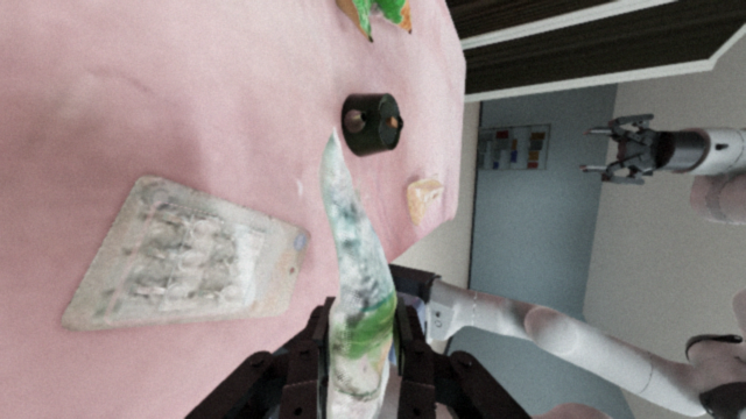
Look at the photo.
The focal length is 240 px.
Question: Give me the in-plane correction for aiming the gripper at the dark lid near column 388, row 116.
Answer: right by 2.9 cm; up by 14.6 cm

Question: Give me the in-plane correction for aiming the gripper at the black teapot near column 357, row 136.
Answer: left by 1.7 cm; up by 11.7 cm

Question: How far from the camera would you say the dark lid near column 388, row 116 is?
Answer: around 35.5 cm

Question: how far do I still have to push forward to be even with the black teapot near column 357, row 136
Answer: around 22.9 cm

